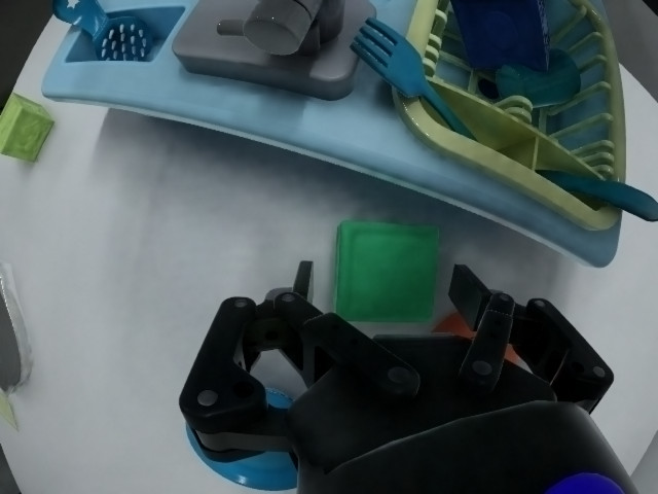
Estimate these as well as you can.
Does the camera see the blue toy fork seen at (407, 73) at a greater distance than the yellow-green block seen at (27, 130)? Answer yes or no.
No

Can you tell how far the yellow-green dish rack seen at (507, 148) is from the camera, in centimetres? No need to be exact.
13 centimeters

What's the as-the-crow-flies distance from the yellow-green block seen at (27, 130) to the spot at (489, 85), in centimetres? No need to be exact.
43 centimeters

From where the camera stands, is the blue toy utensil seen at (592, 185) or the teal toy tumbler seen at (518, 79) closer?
The blue toy utensil

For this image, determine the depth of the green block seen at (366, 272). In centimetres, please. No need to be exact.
15 centimeters

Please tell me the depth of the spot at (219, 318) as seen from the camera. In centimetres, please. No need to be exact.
10 centimeters

